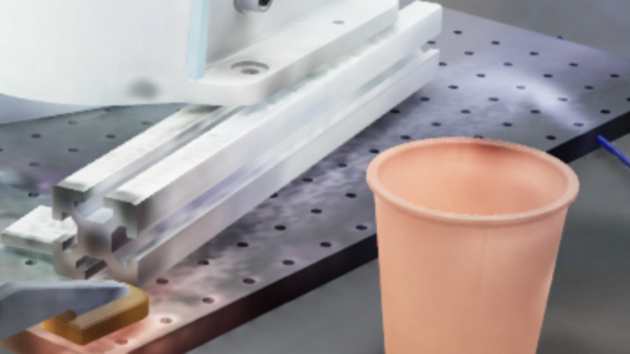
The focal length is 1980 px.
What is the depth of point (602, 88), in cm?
103.3
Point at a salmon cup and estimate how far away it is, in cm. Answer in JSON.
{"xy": [446, 333], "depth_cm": 73.4}
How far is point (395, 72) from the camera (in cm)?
98.6
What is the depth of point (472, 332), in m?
0.732
